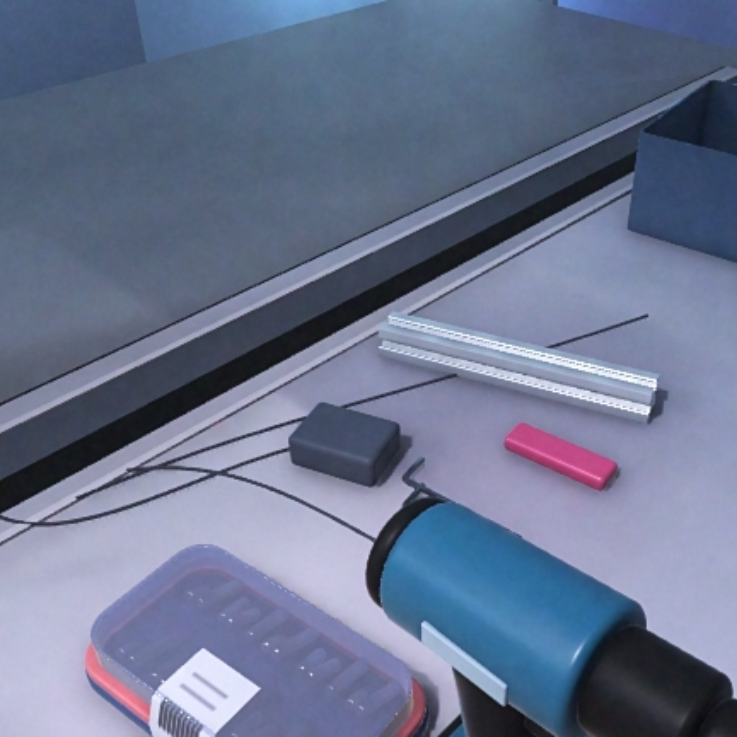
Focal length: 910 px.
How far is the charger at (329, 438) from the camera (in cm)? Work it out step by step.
Real span ≈ 7.5 cm
Edge pixels: (295, 428), (393, 458)
Apparent span = √((393 - 295)² + (458 - 428)²) = 102 px
Depth = focal length · real span / apparent span = 910 · 7.5 / 102 = 66.9 cm
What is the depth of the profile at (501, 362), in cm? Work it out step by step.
Real span ≈ 23.6 cm
Edge pixels: (378, 333), (655, 399)
Apparent span = √((655 - 378)² + (399 - 333)²) = 285 px
Depth = focal length · real span / apparent span = 910 · 23.6 / 285 = 75.4 cm
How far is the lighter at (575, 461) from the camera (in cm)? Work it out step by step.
Real span ≈ 8.4 cm
Edge pixels: (510, 433), (612, 478)
Apparent span = √((612 - 510)² + (478 - 433)²) = 111 px
Depth = focal length · real span / apparent span = 910 · 8.4 / 111 = 68.9 cm
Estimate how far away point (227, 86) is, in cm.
132.6
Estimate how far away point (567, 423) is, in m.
0.72
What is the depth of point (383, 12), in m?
1.65
